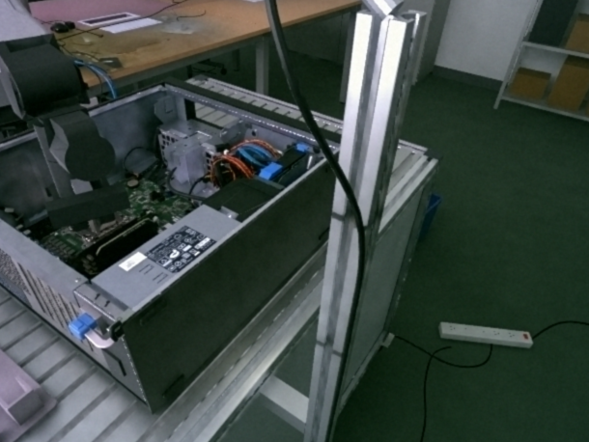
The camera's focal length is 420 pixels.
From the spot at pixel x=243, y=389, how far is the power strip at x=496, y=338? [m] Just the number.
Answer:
1.35
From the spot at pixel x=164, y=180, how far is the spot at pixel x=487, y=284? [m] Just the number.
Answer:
1.53
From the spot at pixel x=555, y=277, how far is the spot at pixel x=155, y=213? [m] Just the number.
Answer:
1.87
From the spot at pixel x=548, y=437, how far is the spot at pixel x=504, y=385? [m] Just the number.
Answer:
0.19
